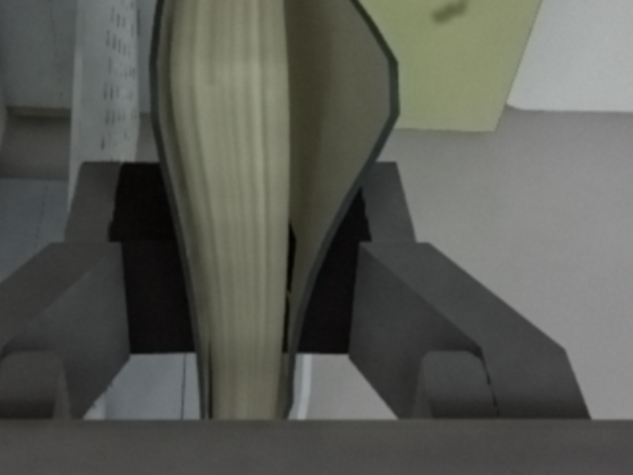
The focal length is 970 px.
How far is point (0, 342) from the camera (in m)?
0.091
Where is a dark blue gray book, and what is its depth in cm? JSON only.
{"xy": [265, 152], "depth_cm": 8.8}
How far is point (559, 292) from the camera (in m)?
0.526
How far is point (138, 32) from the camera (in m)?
0.535
